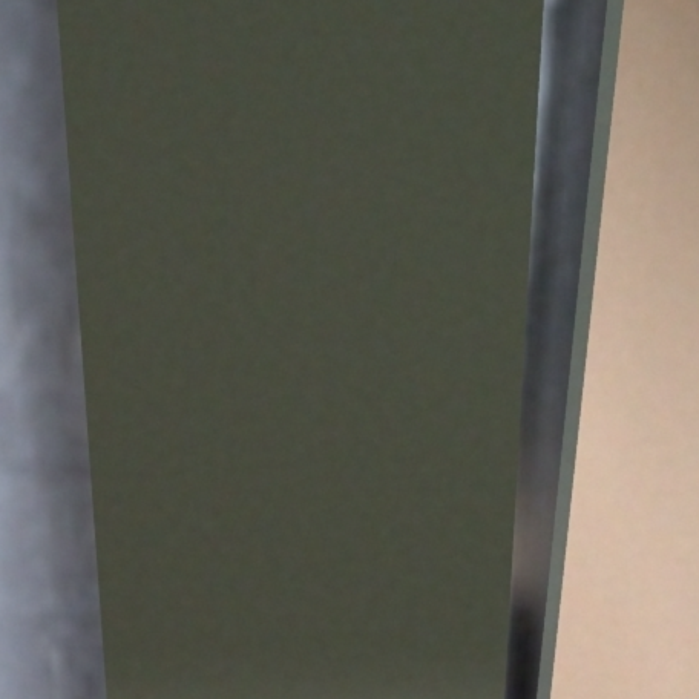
1. Distance between pixel <364, 207> and pixel <656, 258> please
Answer in inches. Leave out the unit.
6.5
2. Which one is less deep in the scene, pixel <571, 661> or pixel <212, 106>?
pixel <212, 106>
3. depth from camera for pixel <364, 207>
Answer in inches. Leave out the unit.
1.7
4. Using depth, how far is pixel <571, 661> from pixel <679, 114> in inches? Leave out the unit.
3.7
